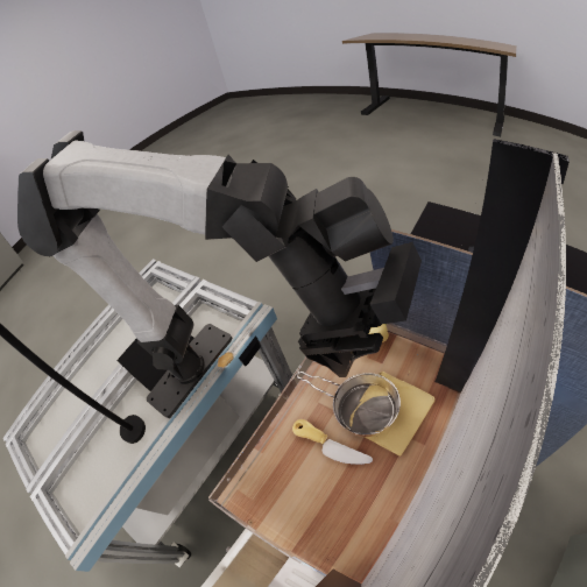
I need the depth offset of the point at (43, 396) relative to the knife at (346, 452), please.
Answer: roughly 0.193 metres
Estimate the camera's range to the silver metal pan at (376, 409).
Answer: roughly 0.473 metres
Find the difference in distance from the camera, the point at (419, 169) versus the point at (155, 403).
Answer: roughly 1.326 metres
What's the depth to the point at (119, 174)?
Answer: roughly 0.259 metres
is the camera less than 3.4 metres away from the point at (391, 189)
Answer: yes
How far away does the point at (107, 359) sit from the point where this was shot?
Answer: roughly 0.717 metres
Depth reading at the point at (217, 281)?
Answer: roughly 1.536 metres
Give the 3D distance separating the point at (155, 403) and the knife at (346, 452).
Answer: roughly 0.349 metres
